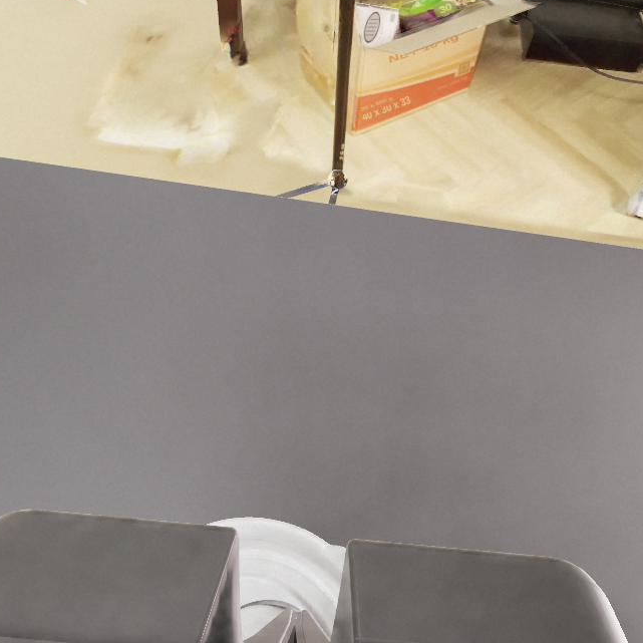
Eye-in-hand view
The distance from the camera to point (240, 251) is 20.3 inches.
The distance between the camera and point (234, 572) comes out to 2.0 inches.
The image puts point (317, 371) at a depth of 18.3 inches.
In camera coordinates, point (384, 291) has a depth of 19.7 inches.
Between point (309, 575) and point (231, 371), the one that lies farther from the camera is point (231, 371).
Measured point to point, point (309, 575) and point (384, 291) are 13.5 inches apart.
From the viewpoint of this photo, point (435, 435) is 17.5 inches away.
